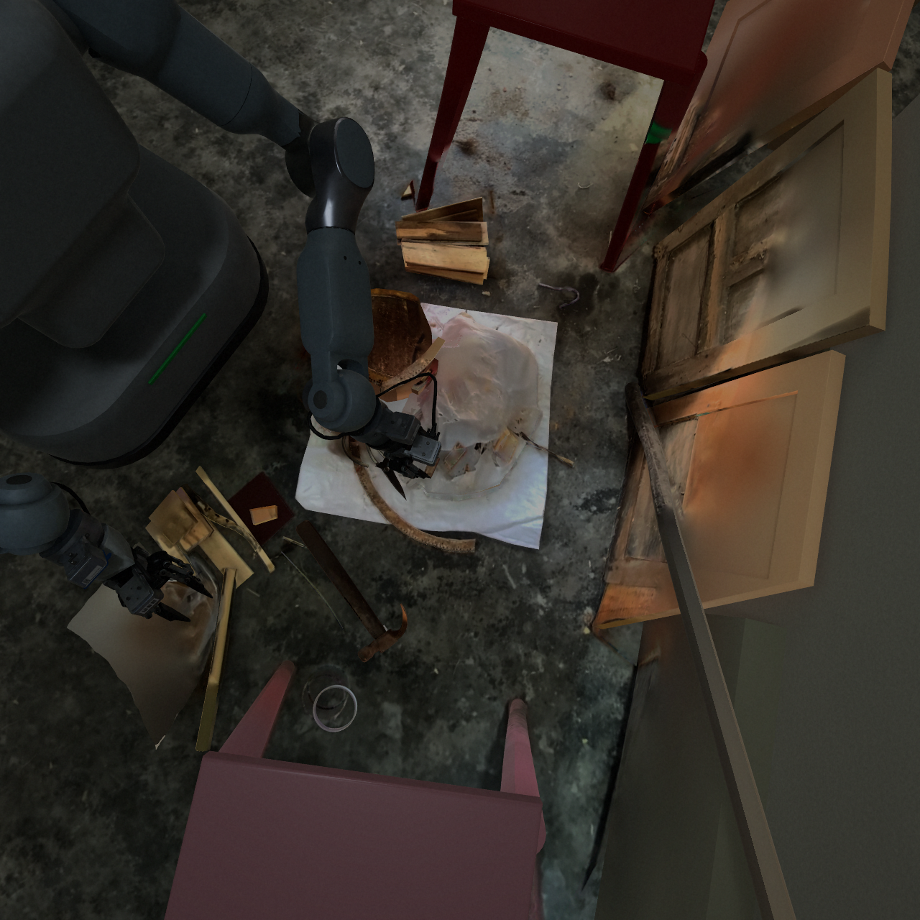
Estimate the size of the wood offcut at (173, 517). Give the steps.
Actual size ≈ 8.2 cm
Opposite edges: (160, 503), (187, 533)
Apparent size = √((187 − 160)² + (533 − 503)²) = 40 px
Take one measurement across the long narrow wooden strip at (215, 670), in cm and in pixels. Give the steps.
Actual size ≈ 33.8 cm
Opposite edges: (203, 750), (232, 568)
Apparent size = √((232 − 203)² + (750 − 568)²) = 184 px
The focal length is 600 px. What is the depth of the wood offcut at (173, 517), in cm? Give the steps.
Distance from the camera = focal length × actual size / apparent size = 600 × 8.2 / 40 = 123.0 cm
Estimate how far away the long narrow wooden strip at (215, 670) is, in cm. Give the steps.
Distance from the camera = focal length × actual size / apparent size = 600 × 33.8 / 184 = 110.2 cm
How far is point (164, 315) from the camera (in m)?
1.038
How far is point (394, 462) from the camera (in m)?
1.041
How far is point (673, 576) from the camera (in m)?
0.931
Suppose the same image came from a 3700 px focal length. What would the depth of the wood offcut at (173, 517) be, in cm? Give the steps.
Distance from the camera = focal length × actual size / apparent size = 3700 × 8.2 / 40 = 758.5 cm
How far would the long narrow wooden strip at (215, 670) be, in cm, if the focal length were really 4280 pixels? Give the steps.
Distance from the camera = focal length × actual size / apparent size = 4280 × 33.8 / 184 = 786.2 cm
